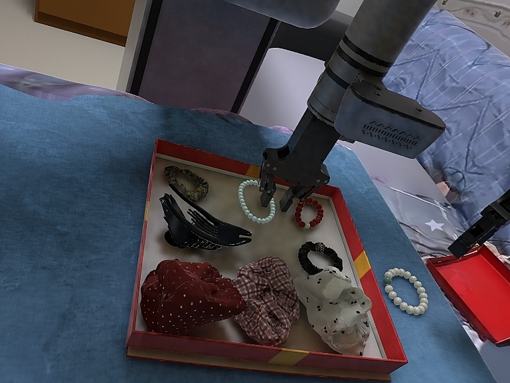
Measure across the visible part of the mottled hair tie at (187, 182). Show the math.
Real size ≈ 6.2 cm
Edges: (164, 168), (206, 195)
Size in the image = √((206 − 164)² + (195 − 168)²) = 50 px
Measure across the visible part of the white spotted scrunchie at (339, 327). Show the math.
Real size ≈ 8.7 cm
Edges: (309, 275), (365, 341)
Size in the image = √((365 − 309)² + (341 − 275)²) = 87 px
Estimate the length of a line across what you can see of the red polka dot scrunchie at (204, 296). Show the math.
Real size ≈ 8.0 cm
Edges: (140, 309), (227, 277)
Size in the image = √((227 − 140)² + (309 − 277)²) = 93 px
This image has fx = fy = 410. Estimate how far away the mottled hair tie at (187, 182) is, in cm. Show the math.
Depth = focal length × real size / size in the image = 410 × 6.2 / 50 = 50.8 cm
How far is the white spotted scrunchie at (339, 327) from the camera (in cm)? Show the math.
Depth = focal length × real size / size in the image = 410 × 8.7 / 87 = 41.0 cm
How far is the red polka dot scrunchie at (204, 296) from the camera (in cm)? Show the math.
Depth = focal length × real size / size in the image = 410 × 8.0 / 93 = 35.3 cm
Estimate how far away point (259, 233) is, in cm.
50.3
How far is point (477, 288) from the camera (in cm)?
116.9
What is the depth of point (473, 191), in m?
1.53
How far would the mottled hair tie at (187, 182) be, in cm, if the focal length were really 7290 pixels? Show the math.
Depth = focal length × real size / size in the image = 7290 × 6.2 / 50 = 904.0 cm
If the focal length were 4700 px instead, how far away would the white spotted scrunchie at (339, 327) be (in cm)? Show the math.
Depth = focal length × real size / size in the image = 4700 × 8.7 / 87 = 470.0 cm
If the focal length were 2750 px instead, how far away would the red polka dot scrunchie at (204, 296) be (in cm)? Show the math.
Depth = focal length × real size / size in the image = 2750 × 8.0 / 93 = 236.6 cm
